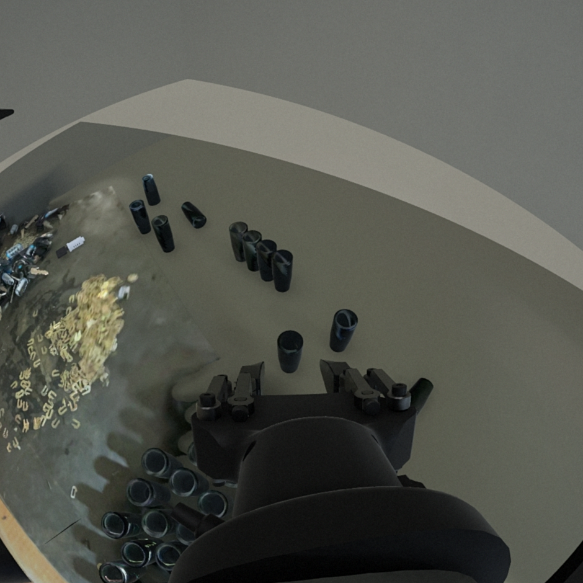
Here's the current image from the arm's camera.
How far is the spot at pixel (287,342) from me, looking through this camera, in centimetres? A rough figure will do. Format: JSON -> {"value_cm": 30}
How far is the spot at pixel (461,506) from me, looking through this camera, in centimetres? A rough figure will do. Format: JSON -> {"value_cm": 4}
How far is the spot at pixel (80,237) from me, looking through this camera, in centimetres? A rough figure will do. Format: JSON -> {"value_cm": 42}
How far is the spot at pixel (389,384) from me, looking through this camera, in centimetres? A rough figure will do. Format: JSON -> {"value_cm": 13}
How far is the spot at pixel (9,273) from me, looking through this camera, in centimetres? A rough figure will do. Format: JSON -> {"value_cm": 36}
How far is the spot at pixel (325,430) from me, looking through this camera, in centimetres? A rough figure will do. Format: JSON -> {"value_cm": 8}
